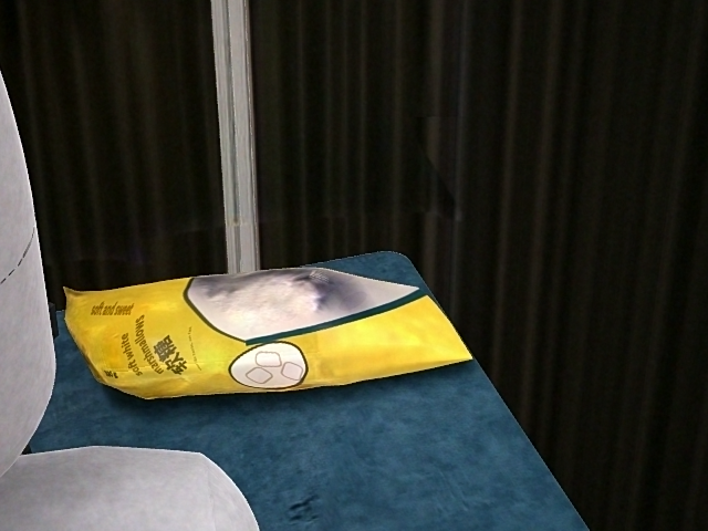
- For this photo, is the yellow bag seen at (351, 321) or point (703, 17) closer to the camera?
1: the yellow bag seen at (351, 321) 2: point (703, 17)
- 1
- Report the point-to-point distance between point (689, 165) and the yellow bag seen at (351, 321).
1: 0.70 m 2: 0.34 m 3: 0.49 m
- 3
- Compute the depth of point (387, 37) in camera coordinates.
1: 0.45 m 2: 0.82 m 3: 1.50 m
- 3
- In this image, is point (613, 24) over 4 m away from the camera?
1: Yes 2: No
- 2
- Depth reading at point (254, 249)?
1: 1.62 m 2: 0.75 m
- 1
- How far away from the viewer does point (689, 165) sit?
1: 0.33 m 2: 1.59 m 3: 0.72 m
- 2
